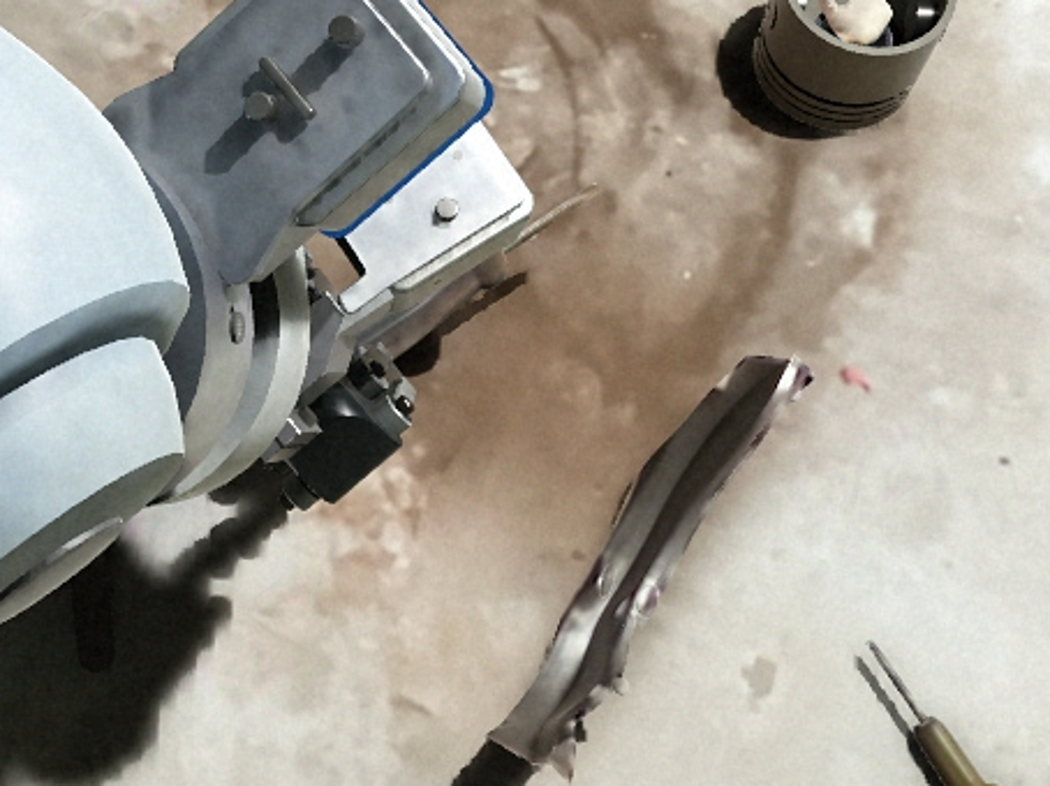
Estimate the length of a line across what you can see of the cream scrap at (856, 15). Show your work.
Physical size ≈ 2.4 cm
Edges: (821, 7), (887, 23)
Size in the image = sqrt((887 - 821)^2 + (23 - 7)^2) = 68 px
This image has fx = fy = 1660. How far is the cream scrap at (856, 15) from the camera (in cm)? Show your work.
Distance = focal length * physical size / size in the image = 1660 * 2.4 / 68 = 58.6 cm
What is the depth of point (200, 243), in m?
0.295
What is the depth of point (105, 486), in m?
0.227
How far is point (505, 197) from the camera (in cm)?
38.9
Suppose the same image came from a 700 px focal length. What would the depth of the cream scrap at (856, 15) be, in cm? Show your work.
Distance = focal length * physical size / size in the image = 700 * 2.4 / 68 = 24.7 cm
